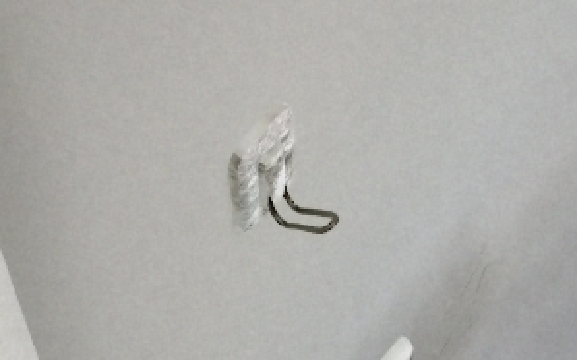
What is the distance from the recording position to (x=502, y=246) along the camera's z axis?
76.3 centimetres

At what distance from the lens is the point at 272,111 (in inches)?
17.98

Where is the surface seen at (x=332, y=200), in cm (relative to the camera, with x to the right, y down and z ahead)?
(1.2, 0.5, 53.9)

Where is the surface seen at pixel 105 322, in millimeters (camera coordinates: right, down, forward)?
(-41, 32, 452)

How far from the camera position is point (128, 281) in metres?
0.449

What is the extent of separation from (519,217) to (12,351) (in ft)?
1.333

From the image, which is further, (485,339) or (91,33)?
(485,339)

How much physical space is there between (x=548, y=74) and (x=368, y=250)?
10.2 cm

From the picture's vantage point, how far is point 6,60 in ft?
1.110

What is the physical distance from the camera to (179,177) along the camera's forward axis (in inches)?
17.15

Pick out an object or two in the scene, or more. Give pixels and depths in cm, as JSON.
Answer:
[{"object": "small wall hook", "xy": [268, 167], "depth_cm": 46.3}]

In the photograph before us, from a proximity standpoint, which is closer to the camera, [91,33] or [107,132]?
[91,33]

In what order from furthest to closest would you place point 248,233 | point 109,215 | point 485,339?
1. point 485,339
2. point 248,233
3. point 109,215

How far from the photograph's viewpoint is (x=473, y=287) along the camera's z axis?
0.762 meters

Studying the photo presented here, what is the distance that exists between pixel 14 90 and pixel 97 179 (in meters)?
0.056

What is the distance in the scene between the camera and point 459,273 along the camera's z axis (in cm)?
72.8

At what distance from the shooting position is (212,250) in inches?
19.00

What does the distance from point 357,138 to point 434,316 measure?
0.221 meters
